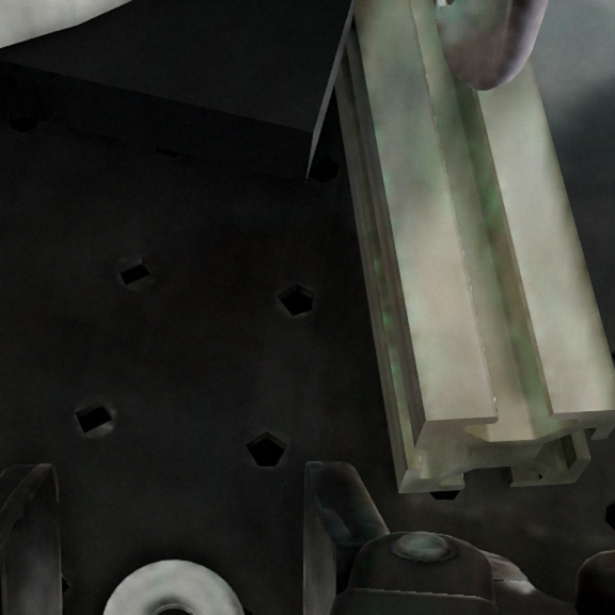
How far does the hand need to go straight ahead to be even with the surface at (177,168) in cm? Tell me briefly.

5.0 cm.

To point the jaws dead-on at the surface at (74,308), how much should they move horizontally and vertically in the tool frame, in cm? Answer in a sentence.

It's 1.8 cm left and 2.6 cm up in the gripper's frame.

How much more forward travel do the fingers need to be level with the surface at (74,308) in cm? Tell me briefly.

3.5 cm in the pointing direction.

